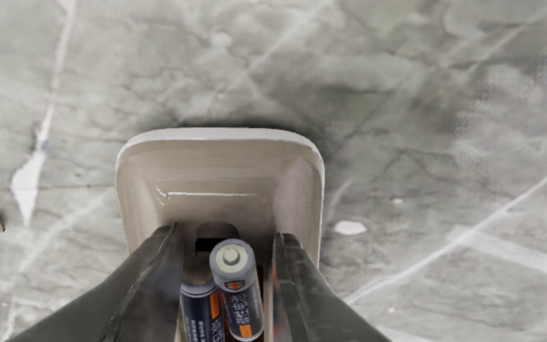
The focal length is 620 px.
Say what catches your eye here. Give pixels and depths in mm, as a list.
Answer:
- battery (236, 272): 137 mm

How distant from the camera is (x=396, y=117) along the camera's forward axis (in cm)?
15.1

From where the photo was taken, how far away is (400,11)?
0.134 meters

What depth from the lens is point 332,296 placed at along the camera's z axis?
10.1 cm

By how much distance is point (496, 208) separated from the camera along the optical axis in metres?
0.168

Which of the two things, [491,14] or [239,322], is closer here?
[491,14]

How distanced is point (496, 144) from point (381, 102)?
3.3cm

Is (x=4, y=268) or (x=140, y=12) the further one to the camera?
(x=4, y=268)

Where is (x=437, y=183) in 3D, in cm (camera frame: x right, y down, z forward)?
(4.3, 0.3, 16.3)

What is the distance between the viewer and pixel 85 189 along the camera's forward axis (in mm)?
165

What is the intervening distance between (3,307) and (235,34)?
0.120 meters

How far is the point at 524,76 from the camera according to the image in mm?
144

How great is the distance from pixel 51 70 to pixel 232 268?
0.203ft

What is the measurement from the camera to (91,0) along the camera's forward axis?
133 mm

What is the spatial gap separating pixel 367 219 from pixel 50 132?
0.283 ft

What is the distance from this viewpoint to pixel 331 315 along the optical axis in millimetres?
93

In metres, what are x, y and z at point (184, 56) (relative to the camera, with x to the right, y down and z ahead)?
(-0.020, -0.026, 0.141)

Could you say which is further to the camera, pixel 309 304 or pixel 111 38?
pixel 111 38
